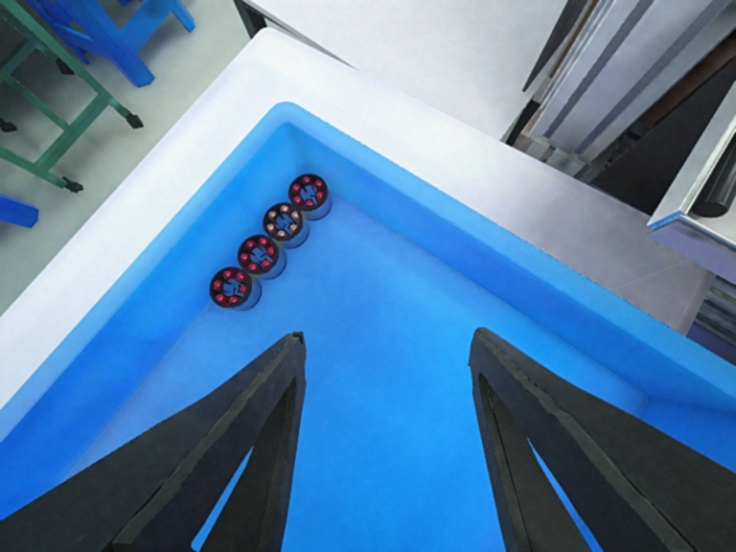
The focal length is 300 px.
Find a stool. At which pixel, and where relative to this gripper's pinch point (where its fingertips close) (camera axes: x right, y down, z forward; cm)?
(147, 19), offset (-82.6, -97.4, 103.2)

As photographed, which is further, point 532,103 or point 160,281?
point 532,103

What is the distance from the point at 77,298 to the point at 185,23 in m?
1.50

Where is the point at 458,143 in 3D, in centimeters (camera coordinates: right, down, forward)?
(8.9, -13.1, 30.1)

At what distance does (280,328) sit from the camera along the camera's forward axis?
0.27 metres

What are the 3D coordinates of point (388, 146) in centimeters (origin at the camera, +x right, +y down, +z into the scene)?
(2.1, -13.0, 30.6)

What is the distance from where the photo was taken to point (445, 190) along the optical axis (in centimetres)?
29.0

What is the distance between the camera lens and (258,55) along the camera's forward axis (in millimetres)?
346

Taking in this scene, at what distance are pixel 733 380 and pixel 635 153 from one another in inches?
7.58

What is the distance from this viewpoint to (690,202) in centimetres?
12.1

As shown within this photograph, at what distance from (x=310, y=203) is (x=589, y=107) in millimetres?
260

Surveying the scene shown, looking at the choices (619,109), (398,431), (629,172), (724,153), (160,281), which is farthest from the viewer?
(629,172)

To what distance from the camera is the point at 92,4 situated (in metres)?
0.99

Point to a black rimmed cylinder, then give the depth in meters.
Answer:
(323, 196), 0.266 meters

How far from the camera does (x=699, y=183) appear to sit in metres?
0.12

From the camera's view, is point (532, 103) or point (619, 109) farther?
point (532, 103)

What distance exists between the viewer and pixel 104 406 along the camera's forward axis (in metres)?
0.24

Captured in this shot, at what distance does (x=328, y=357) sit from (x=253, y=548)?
0.19 meters

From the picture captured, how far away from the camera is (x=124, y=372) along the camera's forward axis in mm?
237
